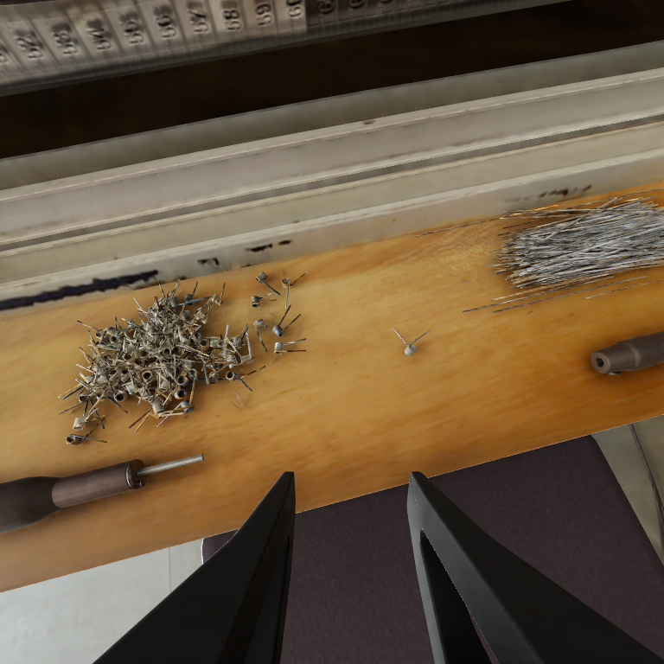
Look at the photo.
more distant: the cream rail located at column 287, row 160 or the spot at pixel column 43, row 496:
The cream rail located at column 287, row 160
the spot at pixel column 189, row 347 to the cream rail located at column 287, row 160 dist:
10 centimeters
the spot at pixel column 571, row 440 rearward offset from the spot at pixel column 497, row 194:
14 centimeters
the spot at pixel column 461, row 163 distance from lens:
18 centimeters
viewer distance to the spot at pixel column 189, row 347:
15 centimeters
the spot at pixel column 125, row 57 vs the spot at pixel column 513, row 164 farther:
The spot at pixel column 513, row 164
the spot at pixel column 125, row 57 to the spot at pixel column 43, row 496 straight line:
15 centimeters
